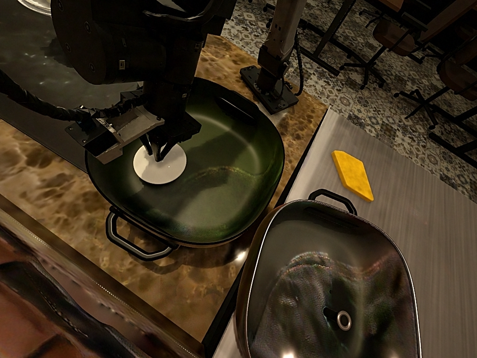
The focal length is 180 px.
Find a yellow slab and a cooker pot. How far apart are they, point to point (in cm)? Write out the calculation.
Yellow slab: pixel (348, 170), depth ≈ 57.6 cm
Cooker pot: pixel (255, 248), depth ≈ 30.8 cm
Gap in the image plane ≈ 36.0 cm
Depth gap = 57.6 − 30.8 = 26.8 cm
Straight-line distance = √(gap in the image plane² + depth gap²) = √(36.0² + 26.8²) = 44.9 cm
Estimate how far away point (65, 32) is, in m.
0.134
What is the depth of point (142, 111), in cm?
22.9
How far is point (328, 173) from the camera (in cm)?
57.4
